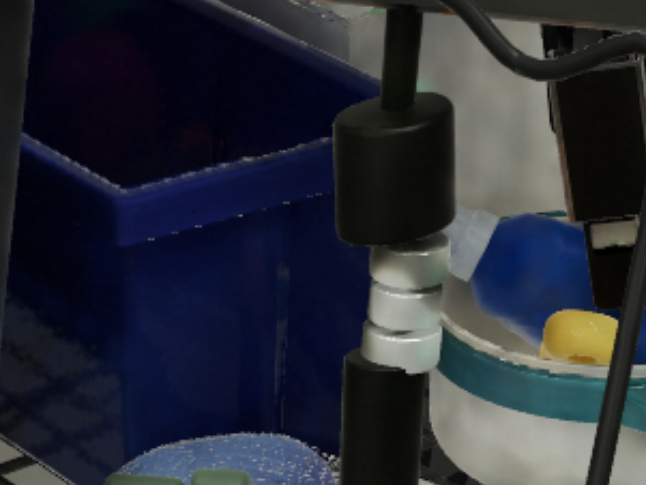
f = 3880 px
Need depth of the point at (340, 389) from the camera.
1.32 m
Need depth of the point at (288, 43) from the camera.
1.35 m
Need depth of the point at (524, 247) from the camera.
1.34 m
